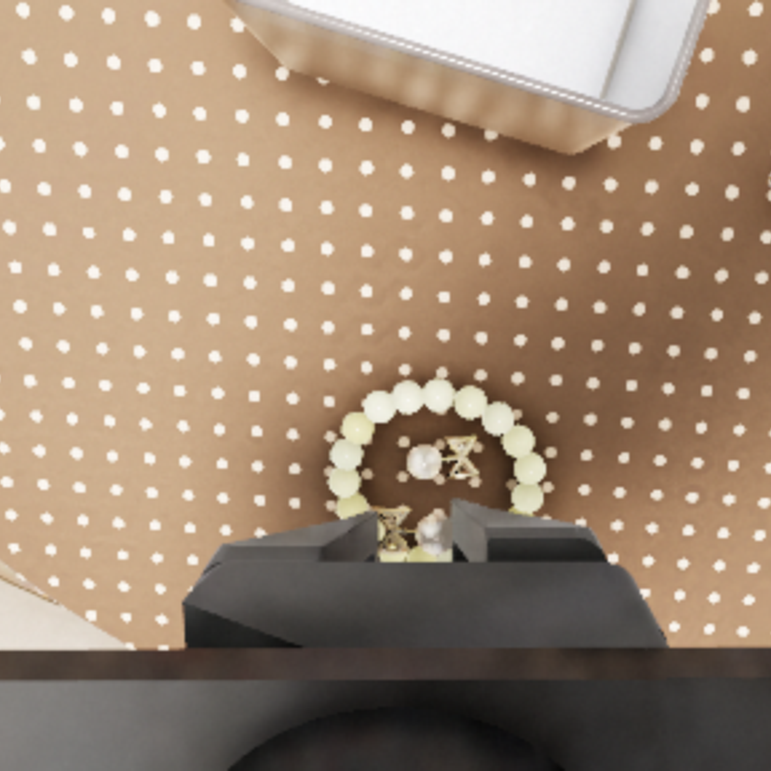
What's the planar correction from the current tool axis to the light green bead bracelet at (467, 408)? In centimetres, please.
Shift 1.6 centimetres to the right and 2.8 centimetres up.
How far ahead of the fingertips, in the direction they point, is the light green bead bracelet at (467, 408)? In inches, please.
Around 1.0 inches forward.
